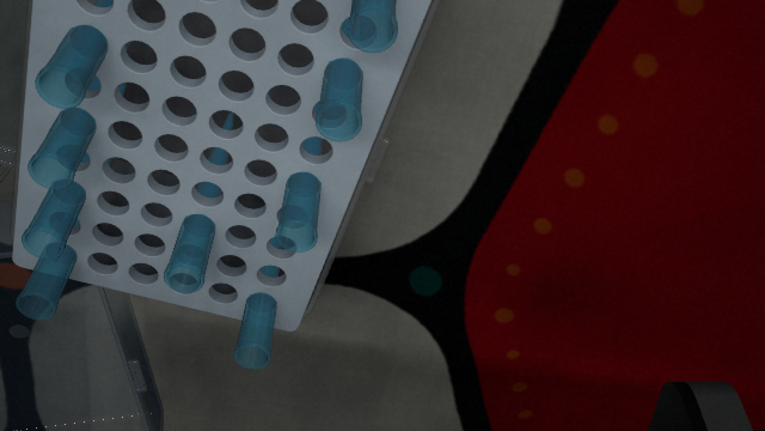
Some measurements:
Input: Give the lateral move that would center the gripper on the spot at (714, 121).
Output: Right 4.4 inches.
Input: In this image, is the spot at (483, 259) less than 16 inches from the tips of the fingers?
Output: Yes.
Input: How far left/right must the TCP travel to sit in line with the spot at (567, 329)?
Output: Right 3.1 inches.
